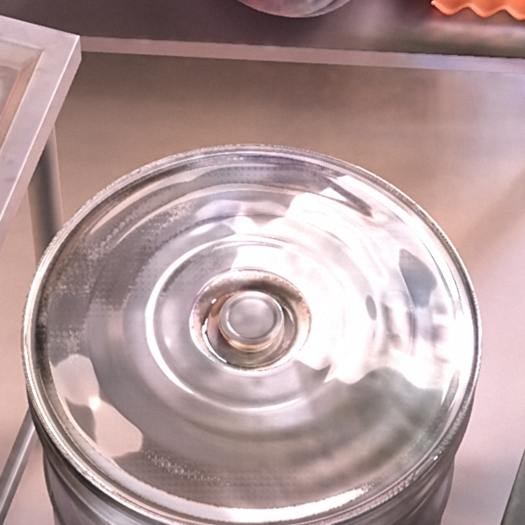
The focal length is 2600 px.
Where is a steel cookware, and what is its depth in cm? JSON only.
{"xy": [355, 319], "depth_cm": 263.0}
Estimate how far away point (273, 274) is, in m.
2.659
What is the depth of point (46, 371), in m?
2.634
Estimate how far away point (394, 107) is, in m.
3.725
